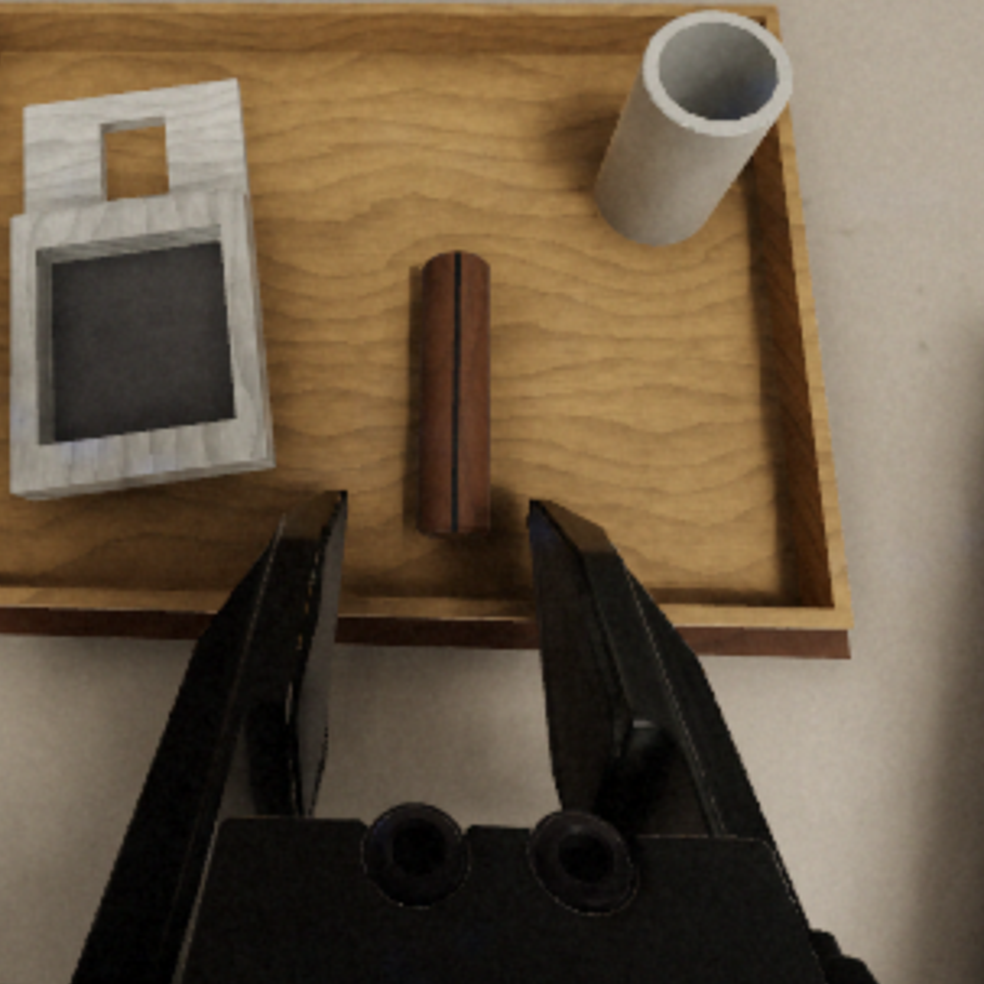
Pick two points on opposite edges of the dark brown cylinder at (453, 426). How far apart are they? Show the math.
Real size ≈ 5.3 cm
Endpoints: (453, 250), (453, 539)
Apparent size = 539 − 250 = 289 px
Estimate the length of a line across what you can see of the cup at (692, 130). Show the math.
Real size ≈ 2.3 cm
Endpoints: (630, 89), (743, 164)
Apparent size = √((743 − 630)² + (164 − 89)²) = 136 px
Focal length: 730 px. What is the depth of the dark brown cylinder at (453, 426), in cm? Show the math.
Depth = focal length × real size ÷ apparent size = 730 × 5.3 ÷ 289 = 13.4 cm
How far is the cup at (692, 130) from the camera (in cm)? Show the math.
Depth = focal length × real size ÷ apparent size = 730 × 2.3 ÷ 136 = 12.3 cm
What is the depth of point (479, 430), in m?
0.13
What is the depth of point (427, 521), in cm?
12.3
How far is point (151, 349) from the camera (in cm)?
14.0
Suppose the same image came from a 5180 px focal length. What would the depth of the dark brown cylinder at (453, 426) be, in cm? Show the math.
Depth = focal length × real size ÷ apparent size = 5180 × 5.3 ÷ 289 = 95.0 cm
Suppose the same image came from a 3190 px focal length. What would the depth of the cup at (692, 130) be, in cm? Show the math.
Depth = focal length × real size ÷ apparent size = 3190 × 2.3 ÷ 136 = 53.9 cm
